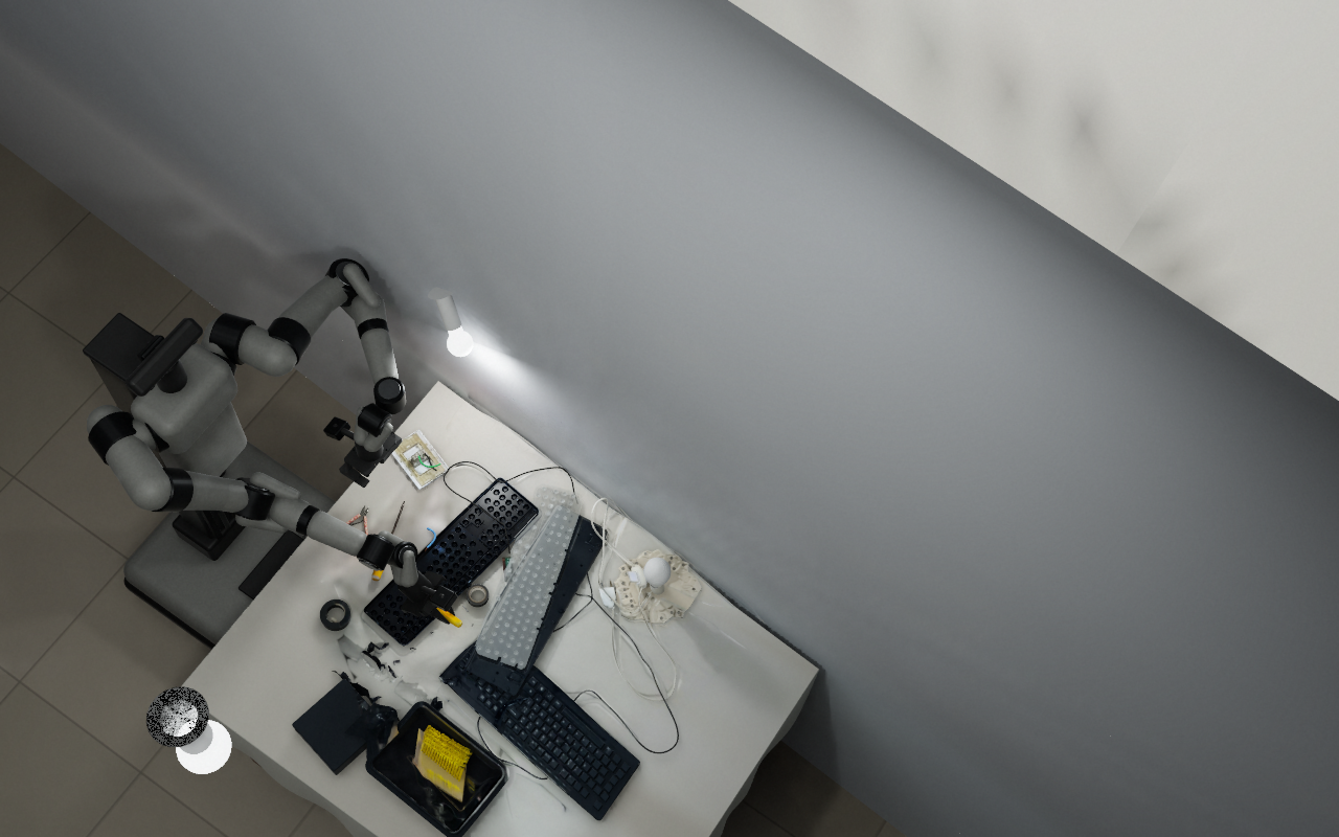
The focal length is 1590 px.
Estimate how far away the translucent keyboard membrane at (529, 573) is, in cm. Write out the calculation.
Real span ≈ 41.7 cm
Edge pixels: (499, 656), (561, 488)
Span in the image = √((561 − 499)² + (656 − 488)²) = 179 px
Distance from the camera = focal length × real span ÷ span in the image = 1590 × 41.7 ÷ 179 = 370.4 cm
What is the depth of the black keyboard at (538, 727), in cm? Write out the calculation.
Real span ≈ 15.8 cm
Edge pixels: (518, 750), (568, 695)
Span in the image = √((568 − 518)² + (750 − 695)²) = 74 px
Distance from the camera = focal length × real span ÷ span in the image = 1590 × 15.8 ÷ 74 = 339.5 cm
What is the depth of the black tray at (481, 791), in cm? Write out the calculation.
Real span ≈ 24.8 cm
Edge pixels: (395, 735), (485, 808)
Span in the image = √((485 − 395)² + (808 − 735)²) = 116 px
Distance from the camera = focal length × real span ÷ span in the image = 1590 × 24.8 ÷ 116 = 339.9 cm
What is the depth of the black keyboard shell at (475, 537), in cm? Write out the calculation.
Real span ≈ 13.5 cm
Edge pixels: (456, 517), (496, 558)
Span in the image = √((496 − 456)² + (558 − 517)²) = 57 px
Distance from the camera = focal length × real span ÷ span in the image = 1590 × 13.5 ÷ 57 = 376.6 cm
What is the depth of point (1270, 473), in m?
1.96
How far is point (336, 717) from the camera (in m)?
3.35
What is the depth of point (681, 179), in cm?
234.0
